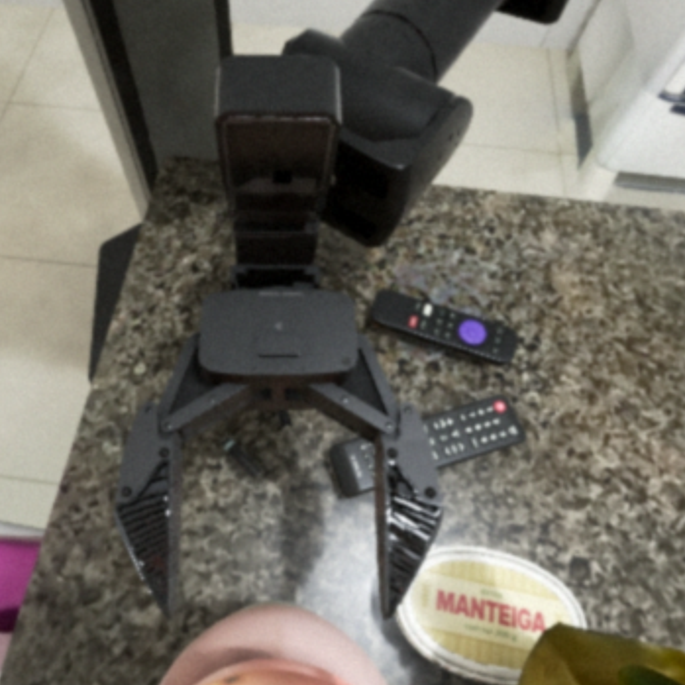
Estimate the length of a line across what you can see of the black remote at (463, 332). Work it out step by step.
True span ≈ 13.8 cm
Edges: (373, 304), (516, 350)
Span in pixels = √((516 - 373)² + (350 - 304)²) = 150 px
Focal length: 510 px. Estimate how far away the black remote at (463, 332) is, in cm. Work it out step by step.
Depth = focal length × true span / span in pixels = 510 × 13.8 / 150 = 46.9 cm
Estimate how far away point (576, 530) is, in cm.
42.0
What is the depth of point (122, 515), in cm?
23.6
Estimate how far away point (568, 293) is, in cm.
51.2
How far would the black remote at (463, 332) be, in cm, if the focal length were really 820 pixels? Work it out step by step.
Depth = focal length × true span / span in pixels = 820 × 13.8 / 150 = 75.4 cm
